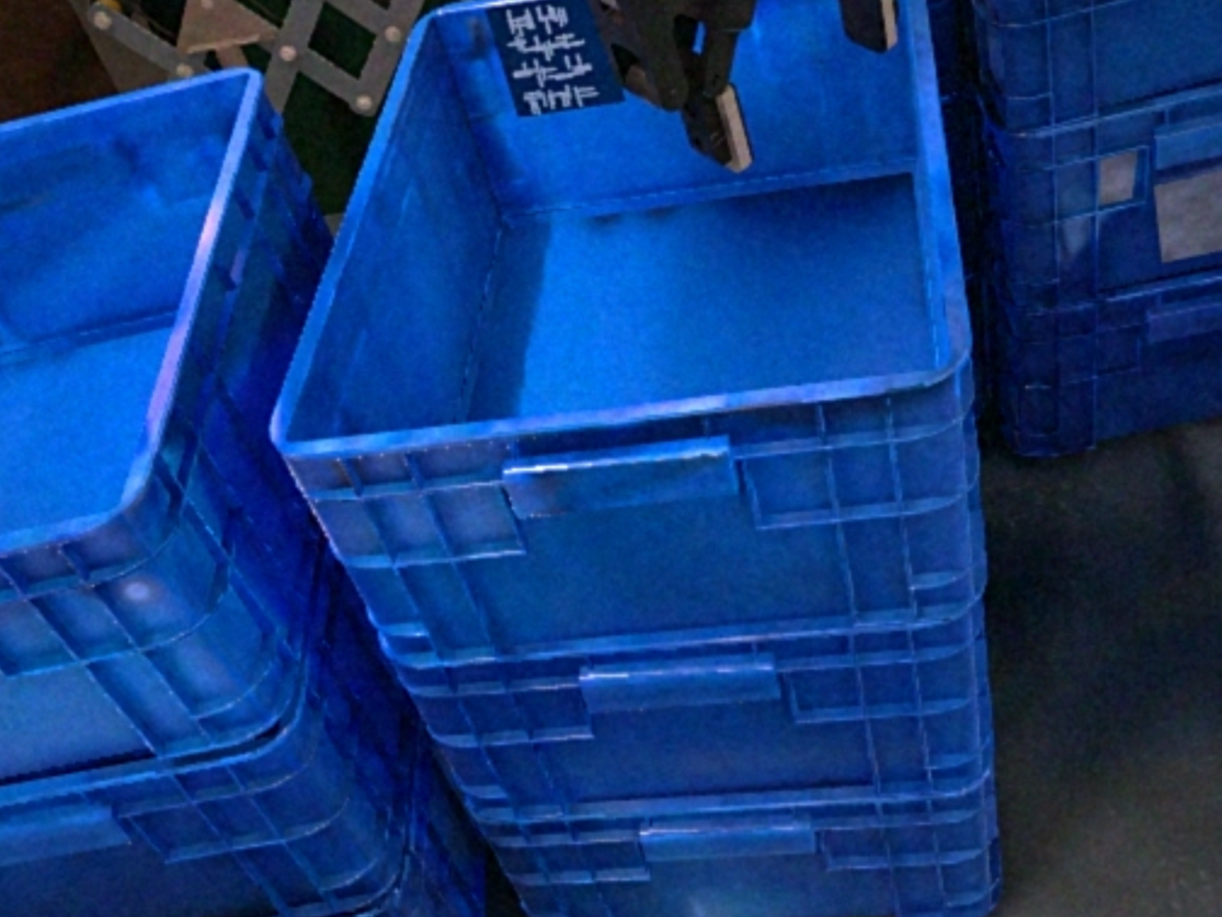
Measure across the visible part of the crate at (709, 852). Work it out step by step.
True size ~ 31.0 cm
Opposite edges: (509, 879), (998, 843)
Apparent size = sqrt((998 - 509)**2 + (879 - 843)**2) = 490 px
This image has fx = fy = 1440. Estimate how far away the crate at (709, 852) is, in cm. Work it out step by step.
Depth = focal length * true size / apparent size = 1440 * 31.0 / 490 = 91.1 cm
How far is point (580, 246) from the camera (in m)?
1.002
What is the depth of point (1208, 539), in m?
1.129
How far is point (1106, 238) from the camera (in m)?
1.059
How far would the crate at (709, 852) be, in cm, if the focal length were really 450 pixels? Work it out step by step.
Depth = focal length * true size / apparent size = 450 * 31.0 / 490 = 28.5 cm
